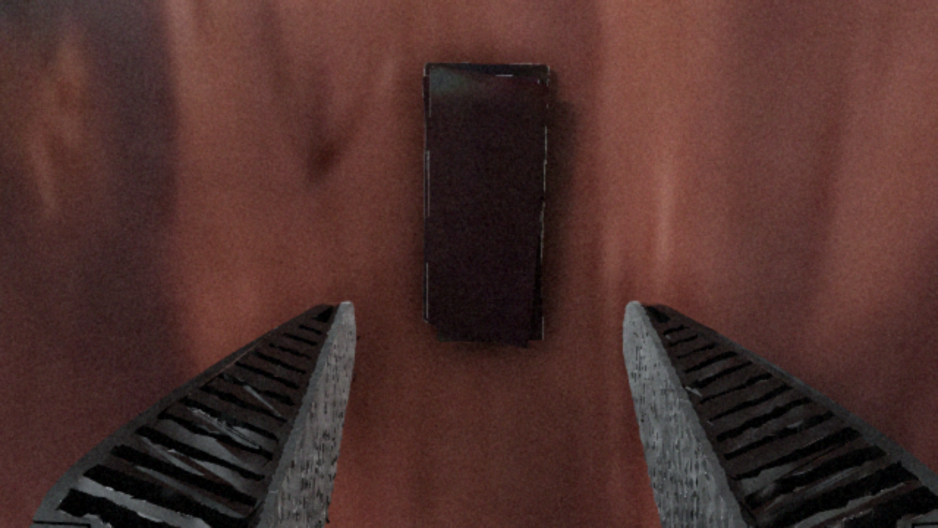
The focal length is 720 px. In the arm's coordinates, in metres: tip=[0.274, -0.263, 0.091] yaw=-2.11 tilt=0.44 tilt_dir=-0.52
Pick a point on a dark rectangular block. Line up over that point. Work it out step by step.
Dark rectangular block: pixel (481, 236)
Where the gripper would land: (487, 275)
Error right in the image ≈ -0.002 m
Error up in the image ≈ 0.008 m
Image right, in the arm's axes = (cos(yaw), sin(yaw)) = (cos(-2.11), sin(-2.11)) = (-0.513, -0.858)
Image up, in the arm's axes = (-sin(yaw), cos(yaw)) = (0.858, -0.513)
Move = error right × image right + error up × image up = -0.002 × (-0.513, -0.858) + 0.008 × (0.858, -0.513) = (0.008, -0.002) m
Target = tip + move = (0.274, -0.263) + (0.008, -0.002) = (0.282, -0.265) m
Distance to move = √(0.008² + (-0.002)²) = 0.008 m
Already lined up (within 0.02 m)? 0.008 < 0.02, so yes
